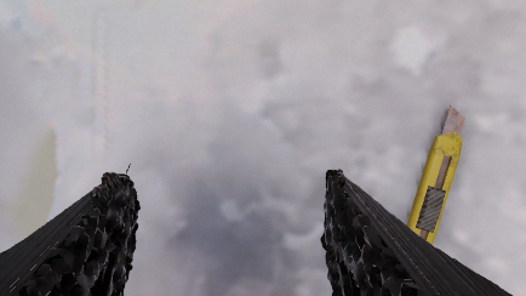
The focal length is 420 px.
left/right shift for the yellow utility knife: 10 centimeters right
lateral correction for the spot at pixel (434, 233): Right
fingertip distance (the spot at pixel (417, 192)): 14 centimeters
the spot at pixel (434, 143) left-right relation to gripper: Right
